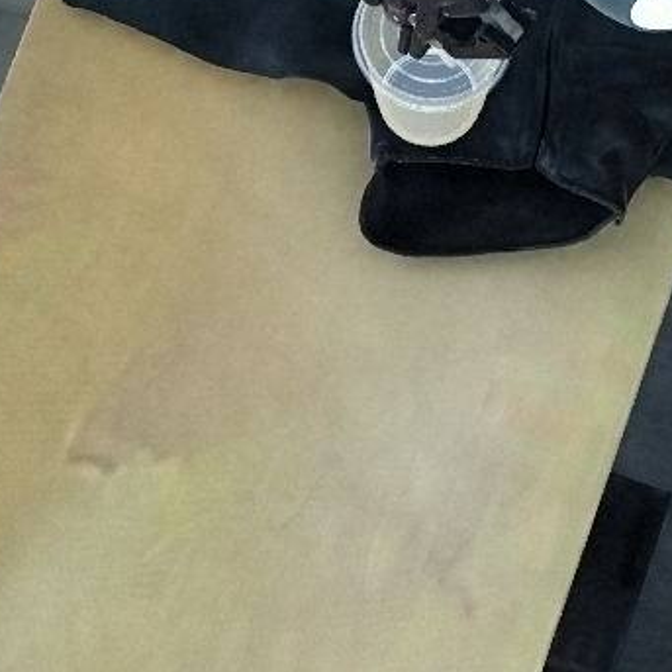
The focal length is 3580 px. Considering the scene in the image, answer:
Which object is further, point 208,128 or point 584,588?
point 584,588

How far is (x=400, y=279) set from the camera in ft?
7.58

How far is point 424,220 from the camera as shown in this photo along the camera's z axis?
2.31 meters

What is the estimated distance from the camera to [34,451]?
2282 millimetres

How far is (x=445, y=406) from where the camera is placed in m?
2.29

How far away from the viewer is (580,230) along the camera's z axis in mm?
2283

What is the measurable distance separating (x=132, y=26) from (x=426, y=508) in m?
0.37

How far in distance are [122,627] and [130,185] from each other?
11.42 inches

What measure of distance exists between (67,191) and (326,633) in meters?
0.34

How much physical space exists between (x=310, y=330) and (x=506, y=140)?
0.17 metres

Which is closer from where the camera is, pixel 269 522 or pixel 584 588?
pixel 269 522

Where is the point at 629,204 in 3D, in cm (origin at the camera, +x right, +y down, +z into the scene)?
(19.1, -8.5, 232.0)

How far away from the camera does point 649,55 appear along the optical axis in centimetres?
231.9

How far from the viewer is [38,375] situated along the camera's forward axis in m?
2.29

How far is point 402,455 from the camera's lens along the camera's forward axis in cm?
228.0

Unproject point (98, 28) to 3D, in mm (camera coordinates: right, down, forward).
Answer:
(-155, -202, 2351)

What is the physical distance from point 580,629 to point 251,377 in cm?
73.9

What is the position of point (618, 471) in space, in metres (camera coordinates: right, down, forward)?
(0.236, 0.113, 2.989)

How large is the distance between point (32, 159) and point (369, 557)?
1.120ft

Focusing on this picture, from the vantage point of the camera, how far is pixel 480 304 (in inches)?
90.72
